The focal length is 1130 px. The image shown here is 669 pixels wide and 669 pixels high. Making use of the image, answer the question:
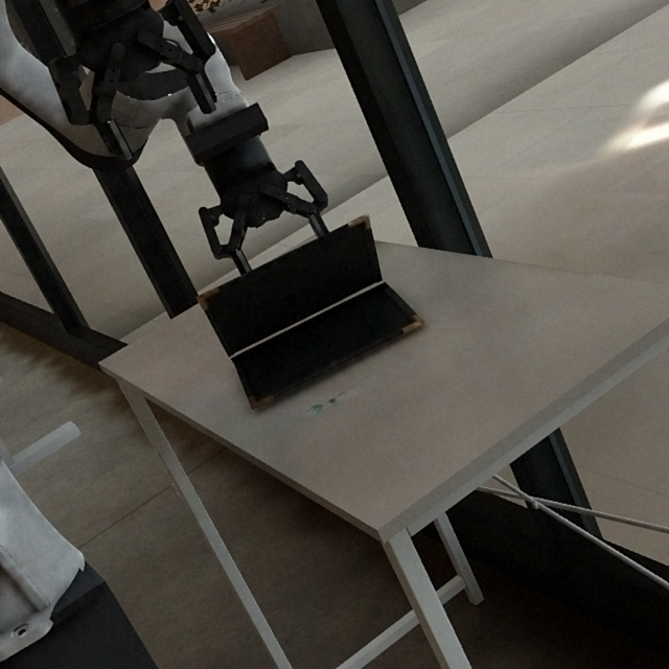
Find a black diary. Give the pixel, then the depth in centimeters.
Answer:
(335, 263), 132.6 centimeters

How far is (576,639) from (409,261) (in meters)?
0.74

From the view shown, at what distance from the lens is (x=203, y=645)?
7.349 feet

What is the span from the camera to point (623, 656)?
1.75 meters

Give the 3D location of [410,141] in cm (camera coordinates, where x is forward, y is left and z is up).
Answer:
(155.6, -10.5, 26.6)

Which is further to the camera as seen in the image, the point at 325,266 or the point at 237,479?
the point at 237,479

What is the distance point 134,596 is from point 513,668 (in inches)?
40.08

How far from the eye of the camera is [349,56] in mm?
1516

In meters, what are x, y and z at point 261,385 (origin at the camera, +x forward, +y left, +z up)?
(1.291, 0.083, -0.058)

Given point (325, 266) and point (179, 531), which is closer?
point (325, 266)

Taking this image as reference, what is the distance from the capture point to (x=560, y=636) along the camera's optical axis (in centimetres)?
184.3

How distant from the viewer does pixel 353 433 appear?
1107mm

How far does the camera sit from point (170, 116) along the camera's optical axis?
1.32 meters

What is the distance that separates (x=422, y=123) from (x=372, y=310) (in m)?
0.34

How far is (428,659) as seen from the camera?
192.7cm

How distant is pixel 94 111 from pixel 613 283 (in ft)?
1.80

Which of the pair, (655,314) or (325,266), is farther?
(325,266)

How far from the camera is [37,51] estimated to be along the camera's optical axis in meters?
2.61
